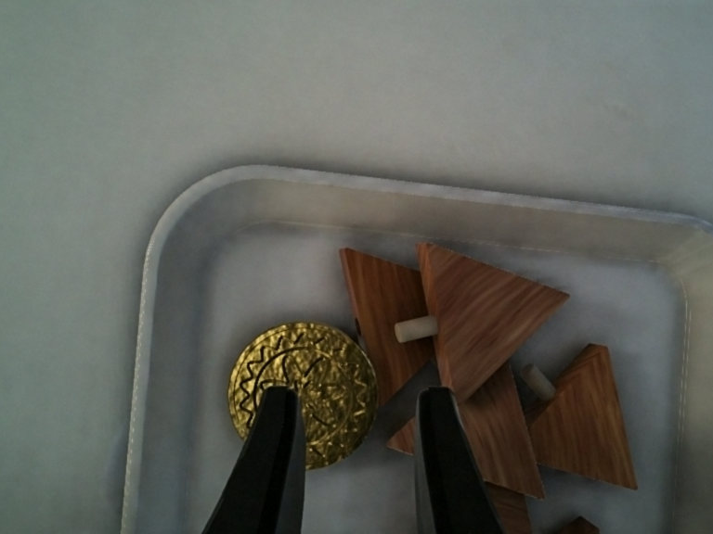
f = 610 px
How much left-right adjustment before the fingers are lined up with the wooden triangle block @ <560, 438>?
A: 55 mm to the left B: 55 mm to the right
B

Forward gap along the tool axis between gripper tips and the wooden triangle block @ <560, 438>?
27 mm.

Test item: indicate whether the wooden triangle @ <476, 299> is located left or right of the gripper.
A: left B: right
B

What's the distance from the claw tips to point <668, 167>?
A: 561 mm B: 1118 mm C: 141 mm D: 281 mm
C

Depth to the wooden triangle @ <476, 299>, please.
A: 159 mm B: 93 mm C: 273 mm
A

